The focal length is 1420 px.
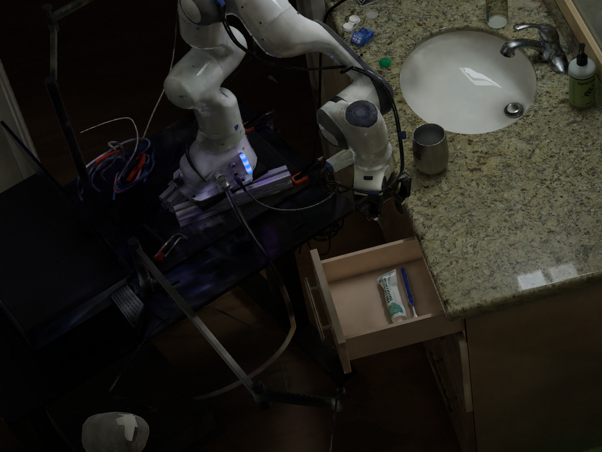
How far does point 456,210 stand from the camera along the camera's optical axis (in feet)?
11.099

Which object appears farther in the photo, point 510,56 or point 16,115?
point 16,115

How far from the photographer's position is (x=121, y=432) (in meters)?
3.062

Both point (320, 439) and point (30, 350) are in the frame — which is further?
point (320, 439)

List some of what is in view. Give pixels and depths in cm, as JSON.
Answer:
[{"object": "silver metal cup", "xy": [427, 137], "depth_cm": 347.5}, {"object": "tap handle", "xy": [551, 33], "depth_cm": 362.6}, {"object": "green soap pump bottle", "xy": [577, 84], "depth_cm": 349.7}, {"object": "blue floss container", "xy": [357, 38], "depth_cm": 383.1}, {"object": "metal tap", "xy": [552, 58], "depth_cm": 367.0}]

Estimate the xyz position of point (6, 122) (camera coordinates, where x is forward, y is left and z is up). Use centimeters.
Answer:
(404.0, 83.8, 29.3)

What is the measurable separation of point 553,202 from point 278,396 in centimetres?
86.9

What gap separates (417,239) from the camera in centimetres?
335.5

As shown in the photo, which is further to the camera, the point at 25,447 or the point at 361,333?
the point at 25,447

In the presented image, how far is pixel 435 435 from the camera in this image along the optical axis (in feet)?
12.970

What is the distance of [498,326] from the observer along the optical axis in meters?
3.296

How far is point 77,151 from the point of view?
3.673m

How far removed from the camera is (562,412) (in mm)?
3604

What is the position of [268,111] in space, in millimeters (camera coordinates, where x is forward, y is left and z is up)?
(3823, 88, 308)

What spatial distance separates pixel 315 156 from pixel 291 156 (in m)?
1.017

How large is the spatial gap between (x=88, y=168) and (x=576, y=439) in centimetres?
201.3

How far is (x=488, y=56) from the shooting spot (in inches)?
152.68

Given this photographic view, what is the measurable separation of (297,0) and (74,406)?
133.1 centimetres
